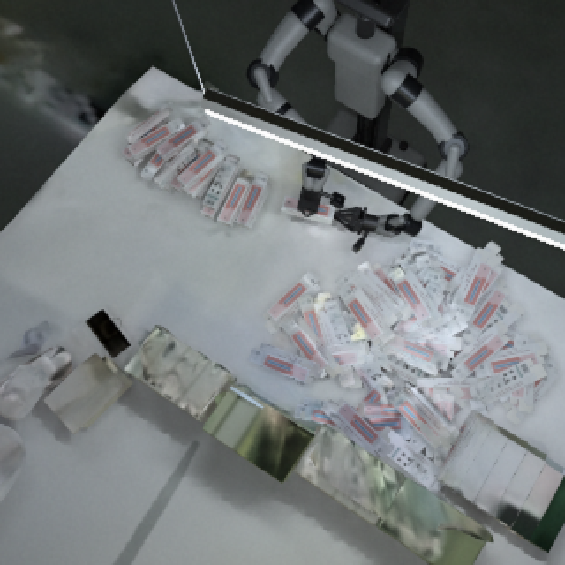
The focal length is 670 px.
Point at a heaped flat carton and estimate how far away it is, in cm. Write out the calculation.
Position in the image: (509, 378)
Endpoints: (473, 398), (541, 364)
Span in pixels = sqrt((541 - 473)**2 + (398 - 364)**2) = 76 px
Physical span ~ 24.8 cm
Distance = focal length * physical span / span in pixels = 670 * 24.8 / 76 = 218.6 cm
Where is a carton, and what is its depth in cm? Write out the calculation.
Position in the image: (509, 458)
Endpoints: (482, 510), (520, 438)
Span in pixels = sqrt((520 - 482)**2 + (510 - 438)**2) = 81 px
Physical span ~ 25.6 cm
Distance = focal length * physical span / span in pixels = 670 * 25.6 / 81 = 211.8 cm
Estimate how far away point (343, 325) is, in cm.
222.9
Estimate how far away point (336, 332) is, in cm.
222.3
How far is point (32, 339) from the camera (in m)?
2.259
